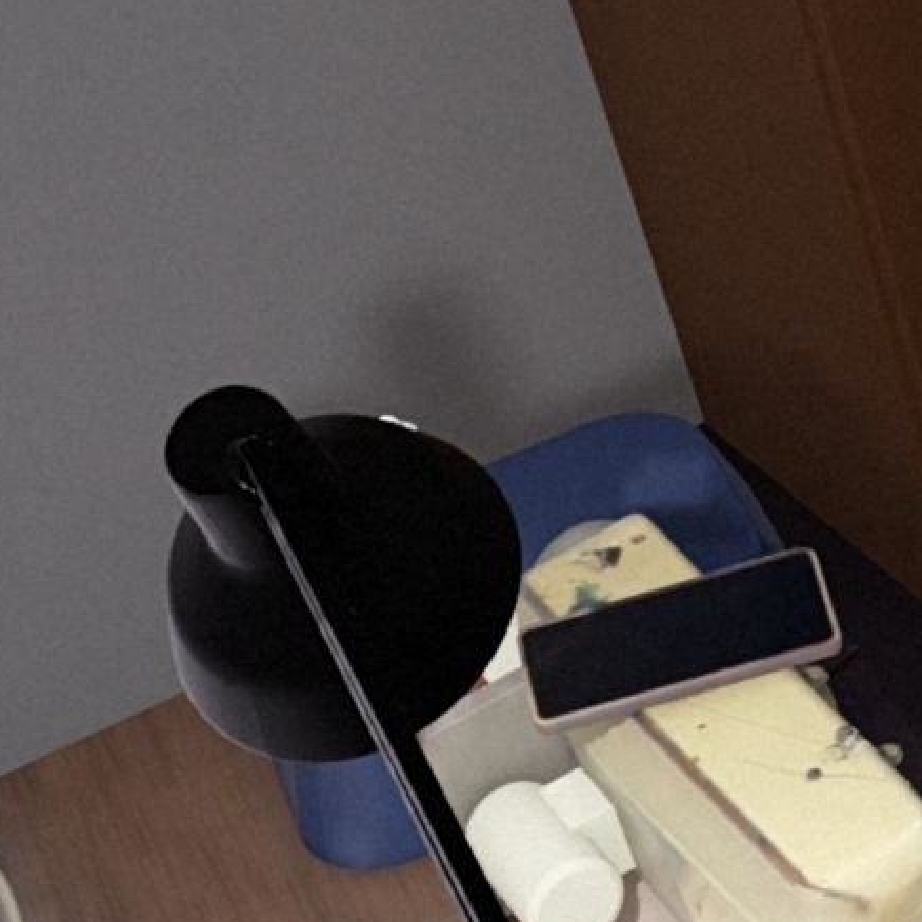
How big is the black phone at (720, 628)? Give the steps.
Physical size ≈ 16.9 cm
Endpoints: (526, 684), (829, 597)
Size in pixels = sqrt((829 - 526)^2 + (684 - 597)^2) = 315 px
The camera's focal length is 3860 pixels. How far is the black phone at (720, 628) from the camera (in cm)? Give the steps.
Depth = focal length * physical size / size in pixels = 3860 * 16.9 / 315 = 207.1 cm
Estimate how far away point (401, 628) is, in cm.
140.1
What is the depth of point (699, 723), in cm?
205.0
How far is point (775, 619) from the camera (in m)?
2.071
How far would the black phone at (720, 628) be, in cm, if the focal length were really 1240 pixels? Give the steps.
Depth = focal length * physical size / size in pixels = 1240 * 16.9 / 315 = 66.5 cm
